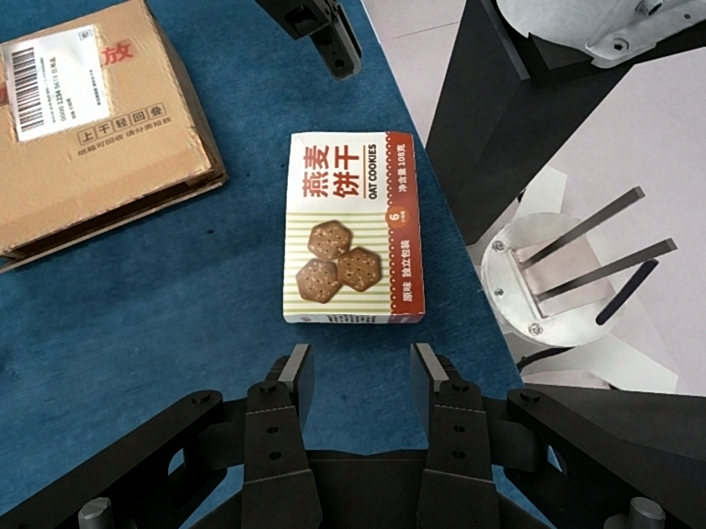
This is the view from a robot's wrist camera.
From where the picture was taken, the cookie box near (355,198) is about 28.1 centimetres away.
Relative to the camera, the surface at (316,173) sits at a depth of 28.5 centimetres.
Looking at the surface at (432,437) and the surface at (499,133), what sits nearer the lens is the surface at (432,437).
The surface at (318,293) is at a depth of 25.4 centimetres.
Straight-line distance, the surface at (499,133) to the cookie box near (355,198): 27.2 centimetres.
